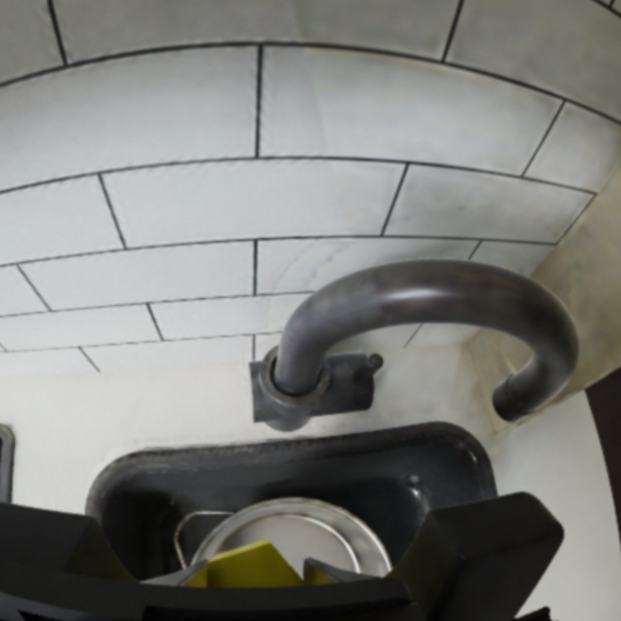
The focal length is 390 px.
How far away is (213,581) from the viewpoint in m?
0.113

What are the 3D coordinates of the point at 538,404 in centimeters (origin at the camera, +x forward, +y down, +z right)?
(15.2, 4.0, 10.4)

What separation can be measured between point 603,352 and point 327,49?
6.47 inches

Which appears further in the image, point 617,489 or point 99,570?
point 617,489

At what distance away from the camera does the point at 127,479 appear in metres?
0.187

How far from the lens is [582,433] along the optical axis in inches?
9.37

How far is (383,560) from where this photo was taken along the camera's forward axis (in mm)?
191

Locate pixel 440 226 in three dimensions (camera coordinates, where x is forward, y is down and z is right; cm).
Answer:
(15.1, -3.4, 5.3)

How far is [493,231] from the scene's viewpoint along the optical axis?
158 millimetres

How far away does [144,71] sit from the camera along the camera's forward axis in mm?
80

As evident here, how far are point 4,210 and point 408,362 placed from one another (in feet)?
0.771

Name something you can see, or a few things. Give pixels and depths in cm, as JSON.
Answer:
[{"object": "tap lever", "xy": [364, 378], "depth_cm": 19.0}, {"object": "tap spout", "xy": [525, 301], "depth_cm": 10.5}]

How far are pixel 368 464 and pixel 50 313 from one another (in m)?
0.201

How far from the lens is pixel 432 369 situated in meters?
0.250

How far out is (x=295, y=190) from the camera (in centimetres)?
12.6

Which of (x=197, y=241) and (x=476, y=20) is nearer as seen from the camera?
(x=476, y=20)

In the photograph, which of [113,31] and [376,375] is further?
[376,375]

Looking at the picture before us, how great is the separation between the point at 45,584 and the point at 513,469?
0.859 feet
